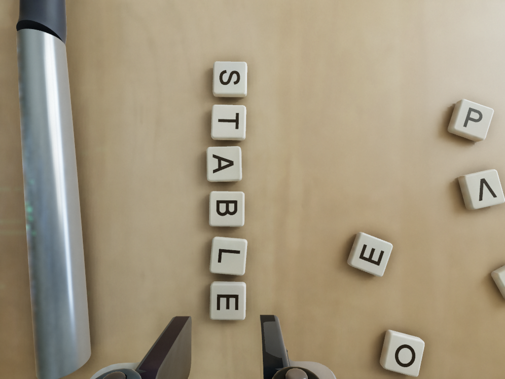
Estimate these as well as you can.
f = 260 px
### So if I just push forward from here, do I pass within 2 inches of the letter tile near (220,167)? Answer yes or no.
no

### So if I just push forward from here, do I pass within 2 inches of the silver rod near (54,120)? Answer yes or no.
no

### So if I just push forward from here, do I pass within 2 inches of the spot at pixel (320,208)? Answer yes or no.
no

### So if I just push forward from here, do I pass within 2 inches of the spot at pixel (378,239)? Answer yes or no.
no

### how far in front of the tool tip is the silver rod, along the approach
Use inches.
0.4

### Say the move that gets the fingers lined up with the spot at pixel (223,56). Use inches. Positive means right and up.
(-0.2, +5.5)

### What forward distance along the approach axis separates the fingertips from the letter tile near (220,167) in inches?
1.2

### With 2.6 inches more along my pointing direction, would I still be short of the spot at pixel (378,239)? Answer yes or no.
no

